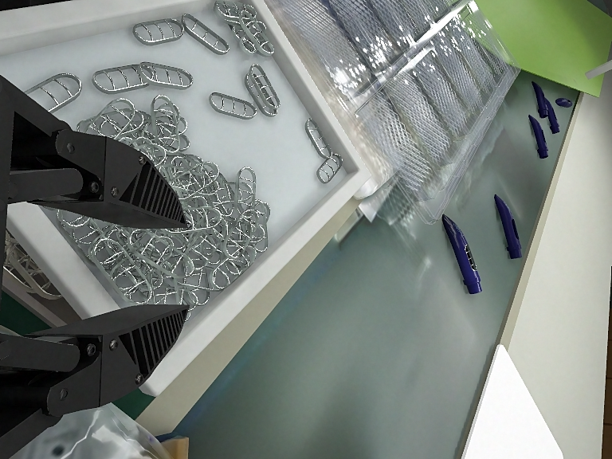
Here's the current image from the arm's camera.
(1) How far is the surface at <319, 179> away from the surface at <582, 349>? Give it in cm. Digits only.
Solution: 102.6
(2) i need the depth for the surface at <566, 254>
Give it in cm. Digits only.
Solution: 113.2
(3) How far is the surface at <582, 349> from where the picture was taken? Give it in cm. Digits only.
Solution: 102.2
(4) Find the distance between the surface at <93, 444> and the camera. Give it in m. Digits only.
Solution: 0.247
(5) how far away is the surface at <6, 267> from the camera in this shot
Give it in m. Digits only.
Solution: 0.286
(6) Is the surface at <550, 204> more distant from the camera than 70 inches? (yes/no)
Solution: No.
